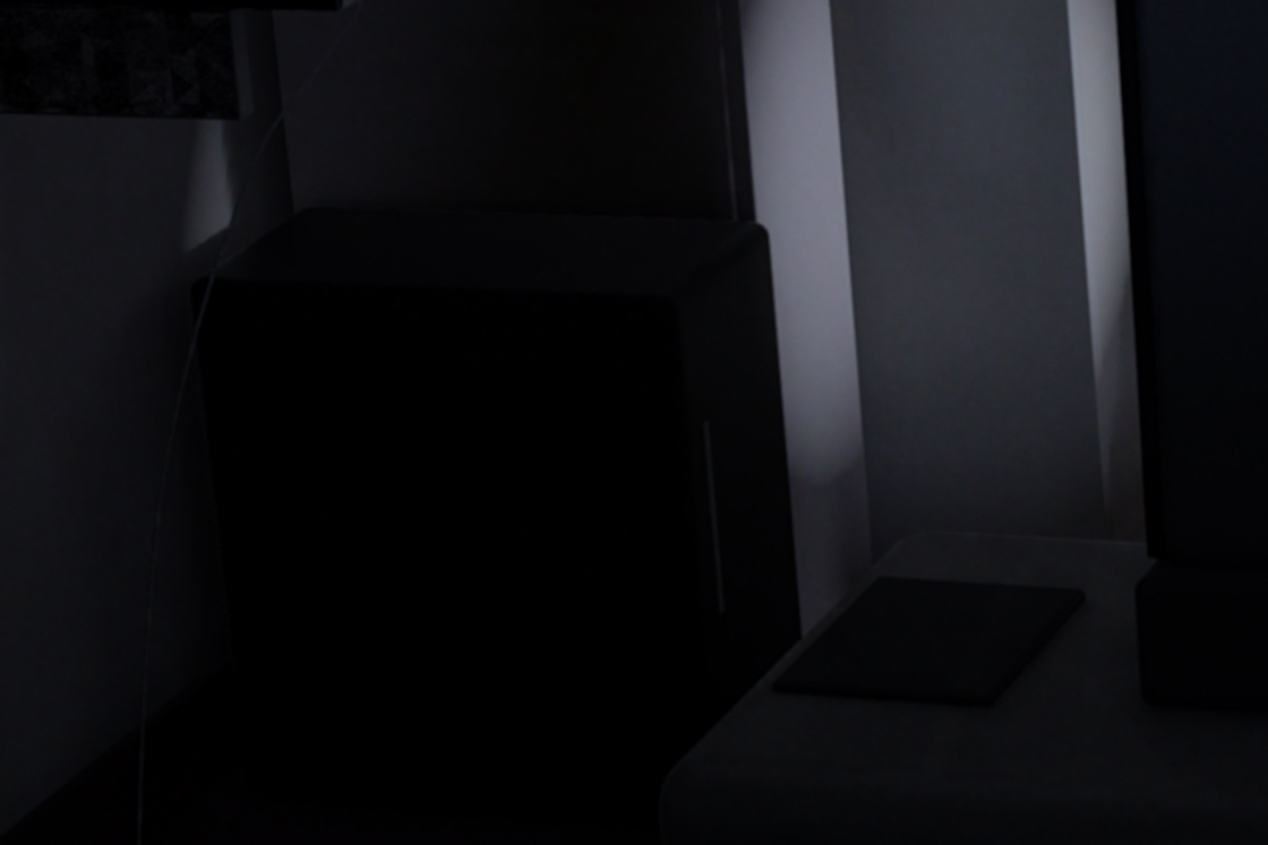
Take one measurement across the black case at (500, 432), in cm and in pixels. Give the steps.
Physical span ≈ 42.4 cm
Opposite edges: (487, 811), (508, 212)
Span in the image = √((508 - 487)² + (811 - 212)²) = 599 px
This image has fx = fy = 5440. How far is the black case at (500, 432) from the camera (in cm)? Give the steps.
Distance from the camera = focal length × physical span / span in the image = 5440 × 42.4 / 599 = 385.1 cm
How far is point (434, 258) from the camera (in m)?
3.81
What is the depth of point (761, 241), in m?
3.82
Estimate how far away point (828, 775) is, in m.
3.37
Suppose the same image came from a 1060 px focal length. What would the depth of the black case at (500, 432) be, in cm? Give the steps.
Distance from the camera = focal length × physical span / span in the image = 1060 × 42.4 / 599 = 75.0 cm
